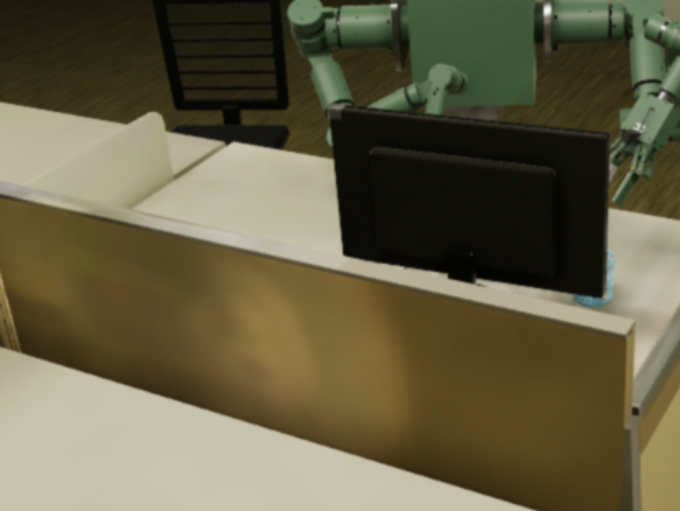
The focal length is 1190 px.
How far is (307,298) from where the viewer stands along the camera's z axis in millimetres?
2182

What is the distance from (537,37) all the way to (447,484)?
1.199 metres

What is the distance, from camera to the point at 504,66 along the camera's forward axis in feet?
9.289

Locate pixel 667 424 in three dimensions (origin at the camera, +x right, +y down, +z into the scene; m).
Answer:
(0.590, 0.304, 2.114)

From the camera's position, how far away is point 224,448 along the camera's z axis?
2.280 metres

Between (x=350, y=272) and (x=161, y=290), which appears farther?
(x=161, y=290)

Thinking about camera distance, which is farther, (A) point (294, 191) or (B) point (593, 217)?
(A) point (294, 191)

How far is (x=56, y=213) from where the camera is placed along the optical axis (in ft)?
8.042

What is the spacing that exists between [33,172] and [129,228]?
0.998 metres

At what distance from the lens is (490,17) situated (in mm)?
2777

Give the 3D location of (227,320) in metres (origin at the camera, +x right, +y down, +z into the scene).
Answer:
(-0.219, 0.127, 2.328)

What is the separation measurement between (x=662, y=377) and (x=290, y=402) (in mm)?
730

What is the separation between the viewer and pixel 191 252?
2.290 metres

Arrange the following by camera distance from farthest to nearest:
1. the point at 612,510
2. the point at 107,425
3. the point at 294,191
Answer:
the point at 294,191 > the point at 107,425 > the point at 612,510

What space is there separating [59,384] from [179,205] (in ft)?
2.099

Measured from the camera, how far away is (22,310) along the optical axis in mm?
2675

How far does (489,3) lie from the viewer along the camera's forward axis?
276.1cm
